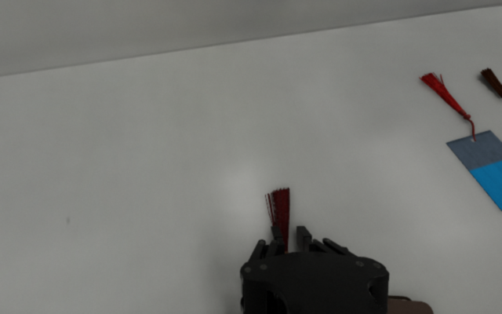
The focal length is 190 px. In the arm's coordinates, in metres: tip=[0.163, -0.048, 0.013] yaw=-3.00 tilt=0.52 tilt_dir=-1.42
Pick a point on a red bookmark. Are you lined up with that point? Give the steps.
Red bookmark: at (284, 211)
Spot straight below the gripper: (286, 236)
Error right in the image: about 0.000 m
Error up in the image: about 0.024 m
Image right, in the arm's axes = (cos(yaw), sin(yaw)) = (cos(-3.00), sin(-3.00)) = (-0.990, -0.141)
Image up, in the arm's axes = (-sin(yaw), cos(yaw)) = (0.141, -0.990)
Move = error right * image right + error up * image up = 0.000 * (-0.990, -0.141) + 0.024 * (0.141, -0.990) = (0.003, -0.024) m
Target = tip + move = (0.163, -0.048) + (0.003, -0.024) = (0.166, -0.072) m
Distance to move = sqrt(0.003^2 + (-0.024)^2) = 0.024 m
Lined up (within 0.02 m)? 0.024 >= 0.02, so no
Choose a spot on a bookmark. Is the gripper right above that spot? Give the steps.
Bookmark: at (481, 145)
Spot straight below the gripper: (286, 236)
Error right in the image: about 0.260 m
Error up in the image: about 0.102 m
Image right, in the arm's axes = (cos(yaw), sin(yaw)) = (cos(-3.00), sin(-3.00)) = (-0.990, -0.141)
Image up, in the arm's axes = (-sin(yaw), cos(yaw)) = (0.141, -0.990)
Move = error right * image right + error up * image up = 0.260 * (-0.990, -0.141) + 0.102 * (0.141, -0.990) = (-0.243, -0.138) m
Target = tip + move = (0.163, -0.048) + (-0.243, -0.138) = (-0.080, -0.186) m
Distance to move = sqrt((-0.243)^2 + (-0.138)^2) = 0.279 m
Lined up (within 0.02 m)? 0.279 >= 0.02, so no
